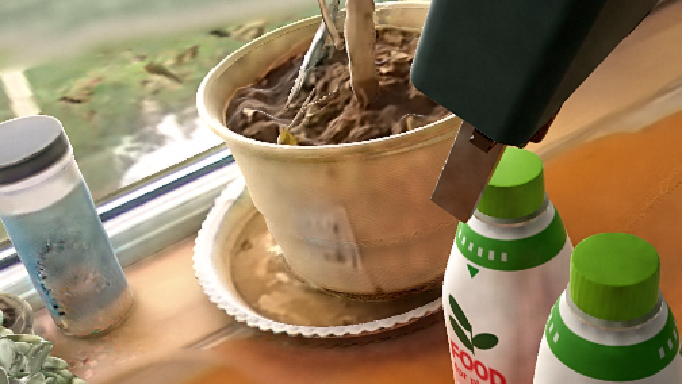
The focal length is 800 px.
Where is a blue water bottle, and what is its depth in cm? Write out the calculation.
Location: (69, 269)
Edges: (25, 269), (105, 231)
Apparent size = sqrt((105 - 25)^2 + (269 - 231)^2) = 89 px
Physical size: about 5.8 cm
Depth = focal length * physical size / apparent size = 800 * 5.8 / 89 = 52.1 cm
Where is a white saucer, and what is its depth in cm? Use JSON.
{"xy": [234, 244], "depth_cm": 63.3}
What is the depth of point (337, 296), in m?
0.57
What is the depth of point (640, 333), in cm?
28.5
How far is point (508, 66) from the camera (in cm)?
21.8
